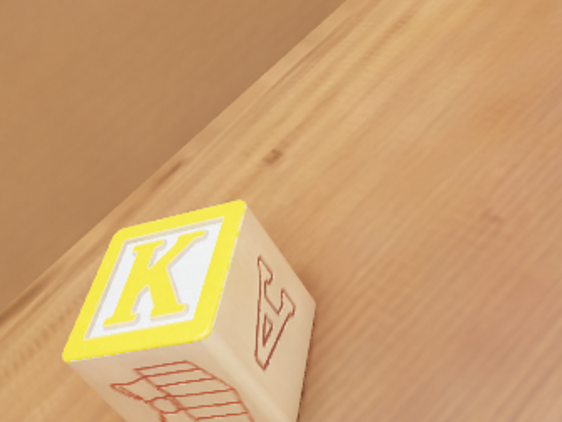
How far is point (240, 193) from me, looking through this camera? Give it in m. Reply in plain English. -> It's 0.201 m away.
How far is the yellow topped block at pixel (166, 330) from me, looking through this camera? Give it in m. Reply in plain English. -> It's 0.130 m away.
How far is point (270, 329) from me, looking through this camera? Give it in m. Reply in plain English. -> It's 0.142 m away.
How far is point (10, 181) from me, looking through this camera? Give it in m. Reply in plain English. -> It's 0.208 m away.
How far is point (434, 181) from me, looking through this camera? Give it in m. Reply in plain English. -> It's 0.171 m away.
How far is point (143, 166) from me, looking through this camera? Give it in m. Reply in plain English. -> It's 0.228 m away.
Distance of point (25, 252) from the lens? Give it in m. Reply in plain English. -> About 0.217 m from the camera.
